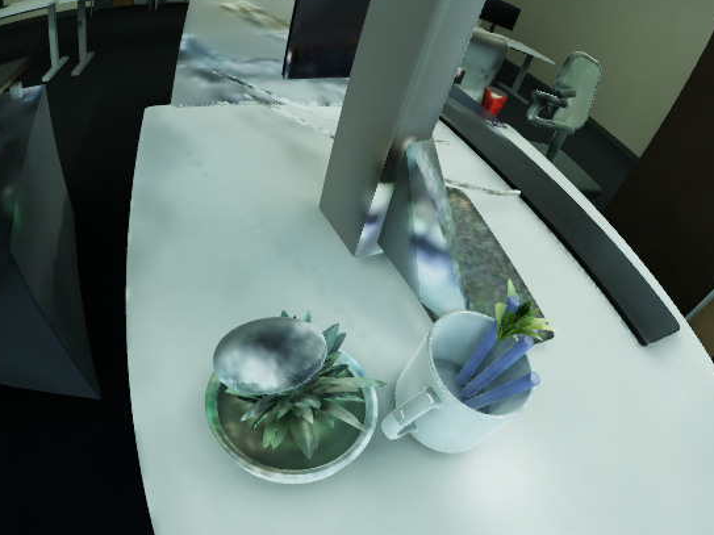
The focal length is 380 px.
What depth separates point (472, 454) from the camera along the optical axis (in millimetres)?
277

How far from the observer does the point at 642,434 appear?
1.052 ft

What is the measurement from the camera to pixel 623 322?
44.8 cm

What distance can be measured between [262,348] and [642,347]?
513mm

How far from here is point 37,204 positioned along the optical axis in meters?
0.77

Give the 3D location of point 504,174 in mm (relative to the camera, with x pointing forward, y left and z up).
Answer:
(627, -259, 167)

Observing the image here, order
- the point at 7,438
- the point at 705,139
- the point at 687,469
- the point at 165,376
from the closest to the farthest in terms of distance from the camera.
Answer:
the point at 165,376 → the point at 687,469 → the point at 7,438 → the point at 705,139

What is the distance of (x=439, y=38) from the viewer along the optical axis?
232mm

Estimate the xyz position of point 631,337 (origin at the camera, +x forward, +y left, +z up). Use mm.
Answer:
(432, -386, -94)

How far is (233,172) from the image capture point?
0.46 meters

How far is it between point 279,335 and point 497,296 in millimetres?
279

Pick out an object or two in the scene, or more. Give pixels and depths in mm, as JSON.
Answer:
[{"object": "planter", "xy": [292, 418], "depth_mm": 199}, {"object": "pens", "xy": [497, 364], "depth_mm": 263}, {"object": "long black slab", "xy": [560, 212], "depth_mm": 592}, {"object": "chair", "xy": [579, 88], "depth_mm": 1077}]

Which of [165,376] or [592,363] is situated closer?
[165,376]

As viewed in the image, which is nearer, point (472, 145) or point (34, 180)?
point (472, 145)

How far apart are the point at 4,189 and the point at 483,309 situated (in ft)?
3.20

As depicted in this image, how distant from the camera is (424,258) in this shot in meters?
0.33

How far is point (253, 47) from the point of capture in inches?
33.80
